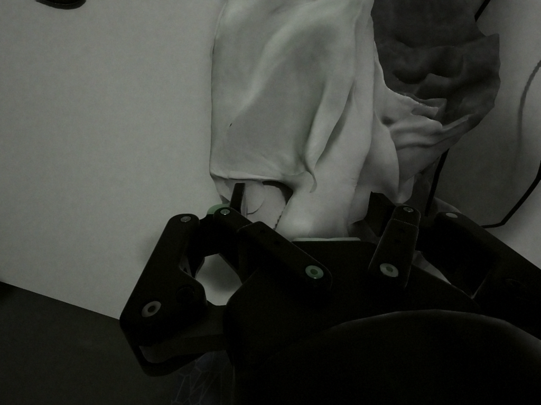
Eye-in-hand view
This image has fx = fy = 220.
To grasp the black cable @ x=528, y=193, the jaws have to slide right.
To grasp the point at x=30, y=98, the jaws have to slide left.
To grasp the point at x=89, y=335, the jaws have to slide left.
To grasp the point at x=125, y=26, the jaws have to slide left.
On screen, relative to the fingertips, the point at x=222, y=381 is lower.
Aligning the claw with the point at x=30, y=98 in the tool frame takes 8.7 inches left and 2.3 inches up.
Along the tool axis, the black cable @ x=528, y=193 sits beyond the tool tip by 1.2 inches.
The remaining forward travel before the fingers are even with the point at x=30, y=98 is 2.5 inches.
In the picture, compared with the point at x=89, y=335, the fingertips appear higher.
